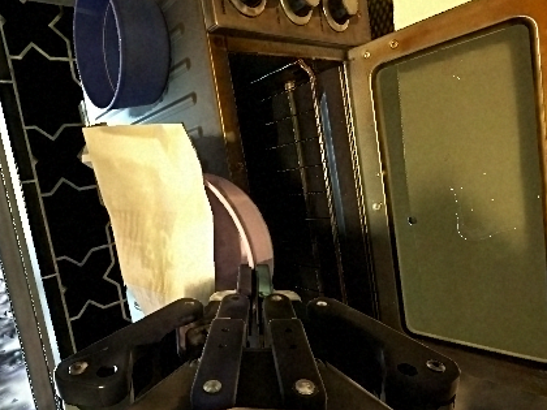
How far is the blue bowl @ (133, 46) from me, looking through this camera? 11.5 in.
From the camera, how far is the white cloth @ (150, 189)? 8.6 in.
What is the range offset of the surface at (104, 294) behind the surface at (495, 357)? 11.0 in.
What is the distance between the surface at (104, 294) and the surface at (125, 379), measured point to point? 23.7 in.
